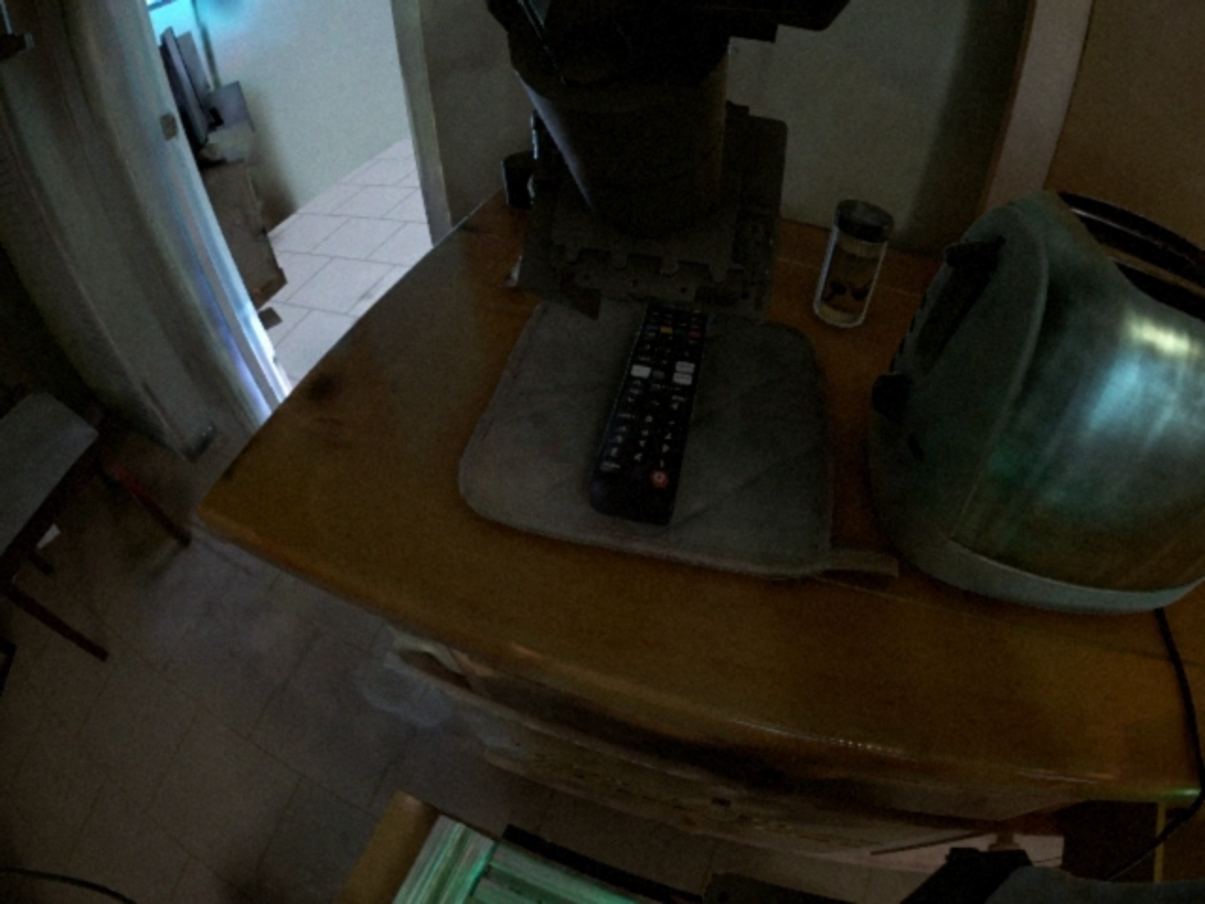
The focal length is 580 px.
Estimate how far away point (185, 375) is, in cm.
134.4
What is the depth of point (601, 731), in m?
0.425
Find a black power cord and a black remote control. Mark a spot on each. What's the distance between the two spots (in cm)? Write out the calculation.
Black power cord: pixel (1192, 726), depth ≈ 18.7 cm
Black remote control: pixel (648, 392), depth ≈ 32.3 cm
Difference in the image plane ≈ 37.9 cm
Depth difference = 32.3 − 18.7 = 13.6 cm
Distance = √(difference in the image plane² + depth difference²) = √(37.9² + 13.6²) = 40.3 cm
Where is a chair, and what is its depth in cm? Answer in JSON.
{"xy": [29, 447], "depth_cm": 85.5}
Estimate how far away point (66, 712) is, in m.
0.931
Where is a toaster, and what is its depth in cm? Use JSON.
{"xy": [1025, 419], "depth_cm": 19.7}
